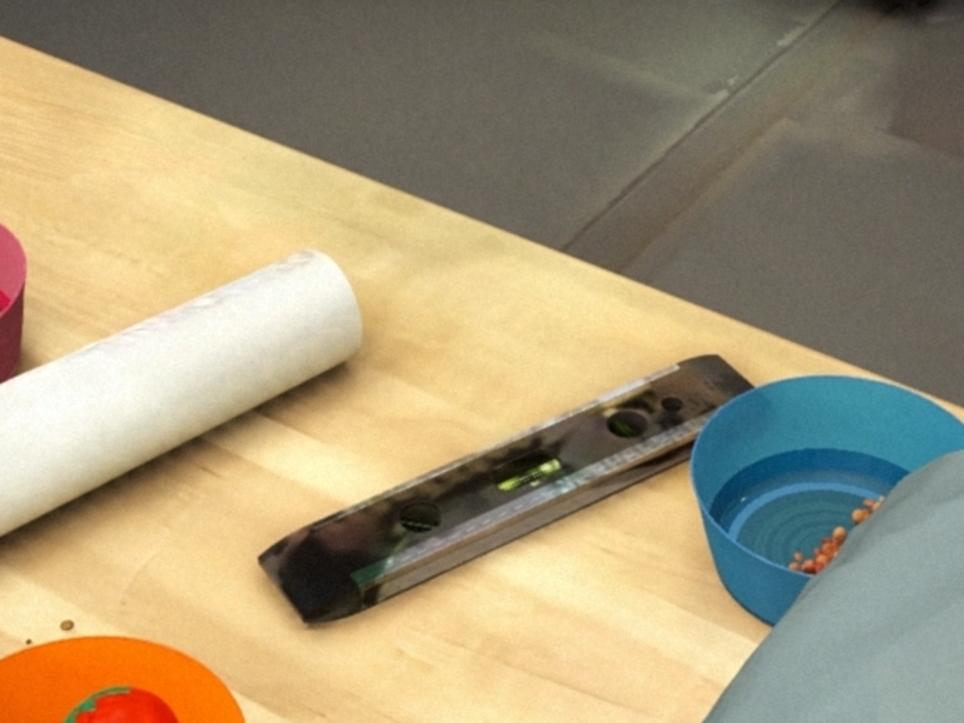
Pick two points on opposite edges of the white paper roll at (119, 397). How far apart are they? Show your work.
Real size ≈ 5.4 cm
Edge pixels: (92, 343), (150, 459)
Size in the image = √((150 - 92)² + (459 - 343)²) = 130 px
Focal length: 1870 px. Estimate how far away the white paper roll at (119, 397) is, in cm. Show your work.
Depth = focal length × real size / size in the image = 1870 × 5.4 / 130 = 77.7 cm
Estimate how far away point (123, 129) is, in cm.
100.6
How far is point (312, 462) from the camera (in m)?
0.816
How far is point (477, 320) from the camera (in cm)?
88.6
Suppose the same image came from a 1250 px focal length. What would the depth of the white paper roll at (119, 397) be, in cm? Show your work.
Depth = focal length × real size / size in the image = 1250 × 5.4 / 130 = 51.9 cm
